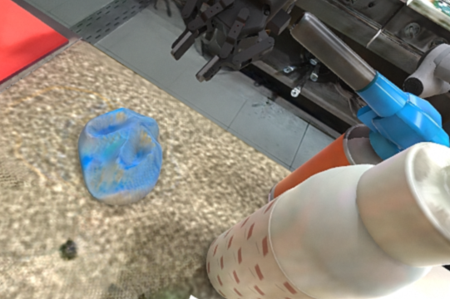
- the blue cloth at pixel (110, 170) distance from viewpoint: 12.6 inches
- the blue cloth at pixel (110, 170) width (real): 3.8 inches
